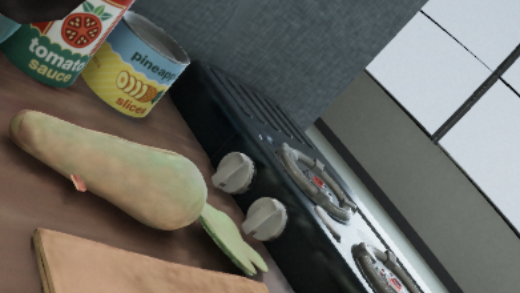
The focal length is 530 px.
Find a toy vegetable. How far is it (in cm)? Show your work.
Position in the image: (156, 203)
Edges: (129, 215), (161, 149)
Apparent size = √((161 - 129)² + (215 - 149)²) = 73 px
Actual size ≈ 4.0 cm
Distance from the camera = focal length · actual size / apparent size = 530 · 4.0 / 73 = 29.0 cm
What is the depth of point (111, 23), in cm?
33.2
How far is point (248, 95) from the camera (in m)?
0.522
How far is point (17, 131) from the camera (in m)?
0.251
